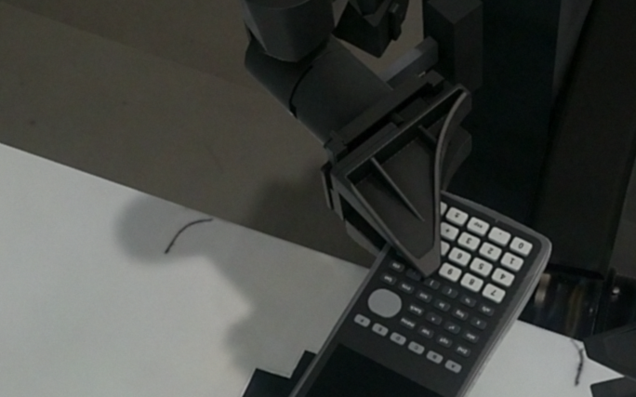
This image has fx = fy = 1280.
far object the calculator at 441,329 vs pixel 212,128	pixel 212,128
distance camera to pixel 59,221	100.8 cm
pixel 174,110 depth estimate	199.3 cm
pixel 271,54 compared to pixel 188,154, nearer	pixel 271,54
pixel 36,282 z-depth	98.2 cm
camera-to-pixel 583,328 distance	115.7 cm
